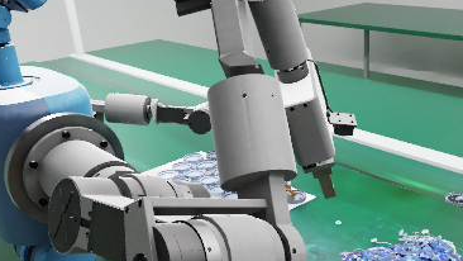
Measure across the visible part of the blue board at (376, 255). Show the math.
Real span ~ 5.5 cm
Edge pixels: (364, 252), (391, 259)
Apparent span = sqrt((391 - 364)**2 + (259 - 252)**2) = 28 px
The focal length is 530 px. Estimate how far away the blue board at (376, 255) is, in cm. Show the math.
Distance from the camera = focal length * real span / apparent span = 530 * 5.5 / 28 = 104.1 cm
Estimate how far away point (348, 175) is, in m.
1.556
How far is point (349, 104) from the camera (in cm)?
219.6
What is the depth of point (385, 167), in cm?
162.6
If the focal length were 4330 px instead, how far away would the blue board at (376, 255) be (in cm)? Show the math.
Distance from the camera = focal length * real span / apparent span = 4330 * 5.5 / 28 = 850.5 cm
